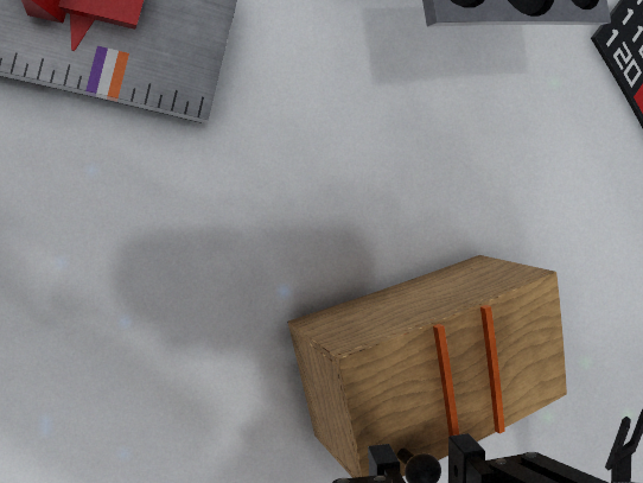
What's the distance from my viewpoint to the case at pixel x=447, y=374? 21.3 cm
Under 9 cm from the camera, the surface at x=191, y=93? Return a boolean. false
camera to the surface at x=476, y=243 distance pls 28.1 cm
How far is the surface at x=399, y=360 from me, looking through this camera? 20.9 cm
